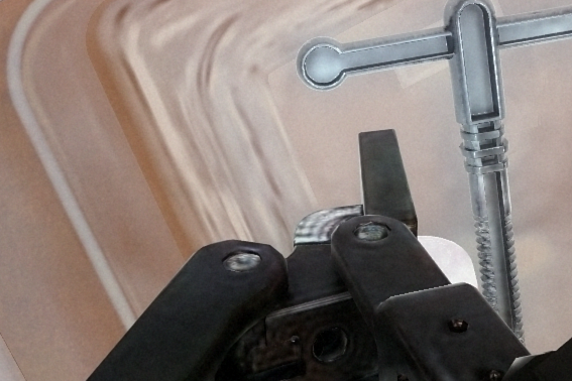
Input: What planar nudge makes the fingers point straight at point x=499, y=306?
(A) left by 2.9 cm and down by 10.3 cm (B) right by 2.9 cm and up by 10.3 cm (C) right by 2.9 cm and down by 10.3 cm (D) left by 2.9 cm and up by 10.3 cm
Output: C
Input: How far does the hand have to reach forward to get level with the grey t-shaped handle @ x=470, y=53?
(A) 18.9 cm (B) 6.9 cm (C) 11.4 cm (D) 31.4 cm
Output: C
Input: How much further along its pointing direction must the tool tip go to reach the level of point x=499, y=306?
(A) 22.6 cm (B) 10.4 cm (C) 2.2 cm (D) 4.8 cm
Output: B
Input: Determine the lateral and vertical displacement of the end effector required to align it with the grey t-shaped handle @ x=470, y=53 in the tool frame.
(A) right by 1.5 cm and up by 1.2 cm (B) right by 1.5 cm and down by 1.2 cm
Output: B
